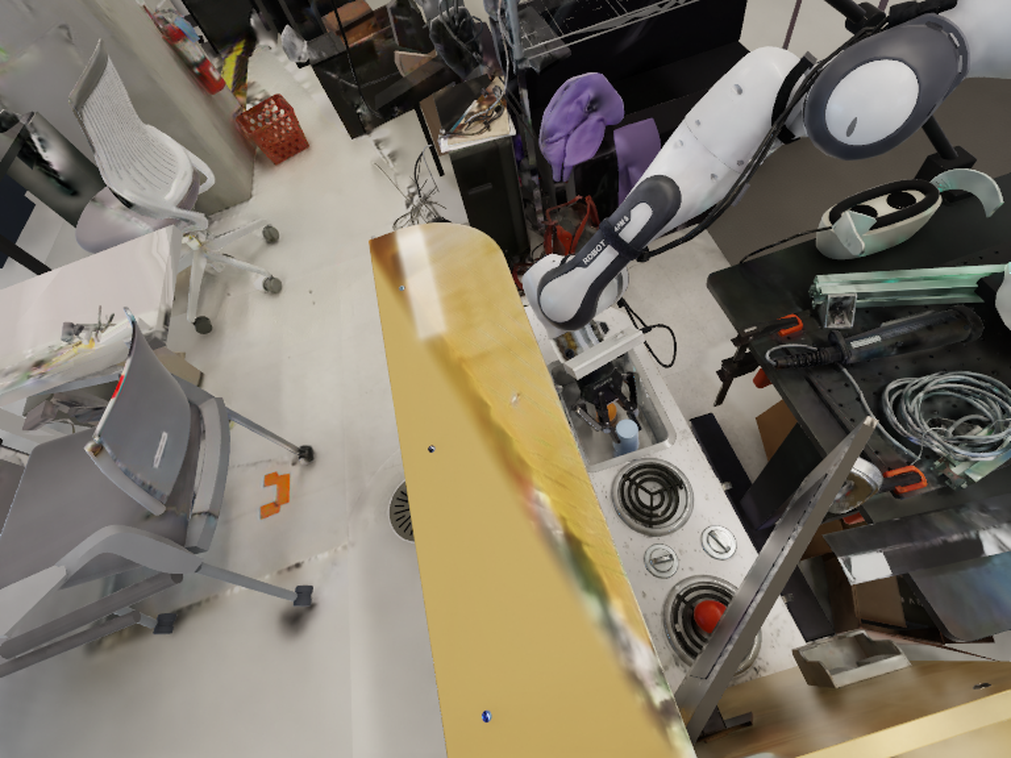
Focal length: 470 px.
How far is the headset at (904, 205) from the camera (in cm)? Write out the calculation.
Physical size ≈ 9.1 cm
Edge pixels: (896, 181), (913, 234)
Size in the image = √((913 − 896)² + (234 − 181)²) = 56 px
Distance = focal length × physical size ÷ size in the image = 470 × 9.1 ÷ 56 = 76.4 cm
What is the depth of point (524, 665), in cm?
35.7
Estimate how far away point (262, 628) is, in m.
1.400
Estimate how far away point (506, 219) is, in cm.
169.2
